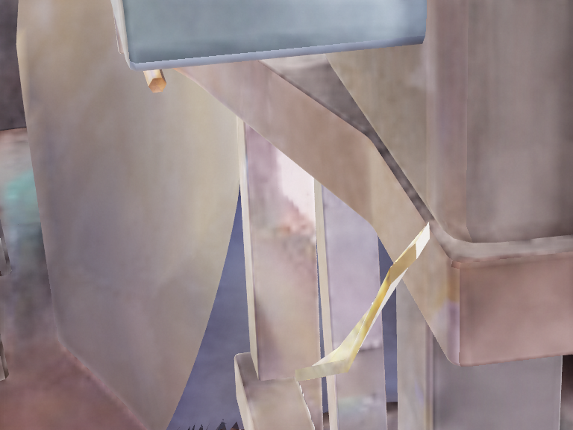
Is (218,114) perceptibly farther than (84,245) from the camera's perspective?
No

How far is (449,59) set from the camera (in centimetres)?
32.8

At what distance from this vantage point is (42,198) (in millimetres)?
1897

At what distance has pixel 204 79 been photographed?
569 mm

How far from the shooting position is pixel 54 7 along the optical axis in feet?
5.810

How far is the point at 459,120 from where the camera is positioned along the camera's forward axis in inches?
13.11

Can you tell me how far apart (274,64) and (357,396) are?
59.2 centimetres

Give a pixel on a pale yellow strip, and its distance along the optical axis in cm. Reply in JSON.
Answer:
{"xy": [338, 361], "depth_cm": 37.7}

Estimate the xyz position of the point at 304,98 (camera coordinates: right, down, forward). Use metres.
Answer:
(0.006, -0.040, 0.468)

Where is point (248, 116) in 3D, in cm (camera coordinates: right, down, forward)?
(-1.5, -3.8, 52.5)

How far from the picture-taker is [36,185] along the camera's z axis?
6.288ft

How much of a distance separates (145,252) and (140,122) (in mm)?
156

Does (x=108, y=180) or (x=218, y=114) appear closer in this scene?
(x=218, y=114)

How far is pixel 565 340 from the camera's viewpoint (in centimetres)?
35.1

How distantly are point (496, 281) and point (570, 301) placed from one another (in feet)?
0.070

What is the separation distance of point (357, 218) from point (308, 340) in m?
0.177

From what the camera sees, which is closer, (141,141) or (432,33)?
(432,33)

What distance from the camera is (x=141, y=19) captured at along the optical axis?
0.328 meters
